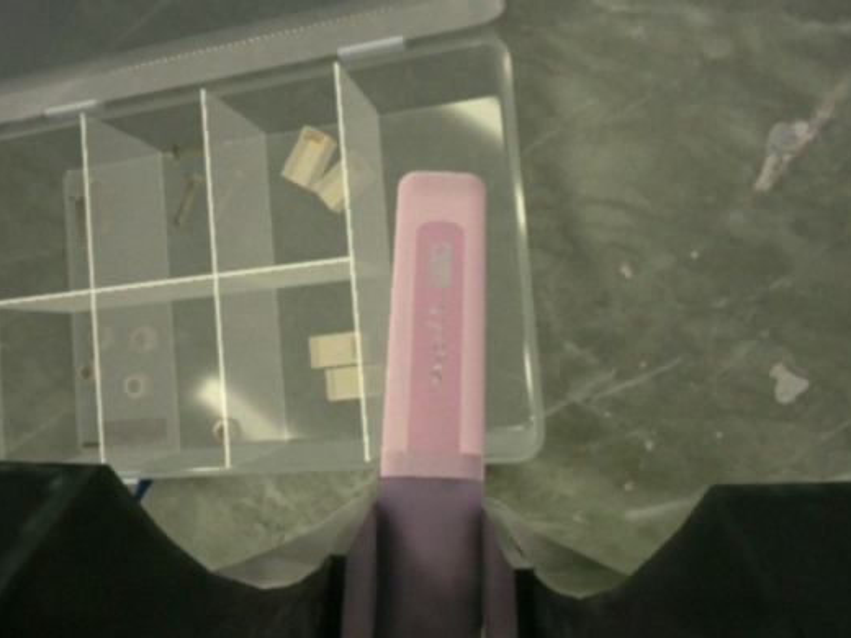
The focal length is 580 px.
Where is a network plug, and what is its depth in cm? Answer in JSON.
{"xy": [310, 169], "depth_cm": 21.8}
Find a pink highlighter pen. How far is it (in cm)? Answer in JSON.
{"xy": [427, 324], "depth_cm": 13.8}
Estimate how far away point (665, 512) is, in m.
0.198
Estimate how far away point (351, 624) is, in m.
0.092
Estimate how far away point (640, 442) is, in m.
0.200
